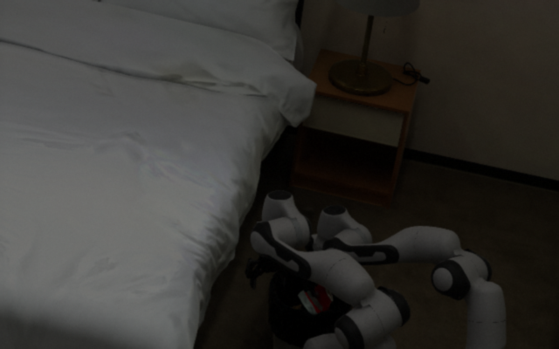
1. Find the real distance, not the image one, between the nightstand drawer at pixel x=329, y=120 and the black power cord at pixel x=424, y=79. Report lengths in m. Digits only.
0.41
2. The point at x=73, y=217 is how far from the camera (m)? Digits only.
4.03
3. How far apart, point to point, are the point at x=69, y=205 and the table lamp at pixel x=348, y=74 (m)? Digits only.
1.49
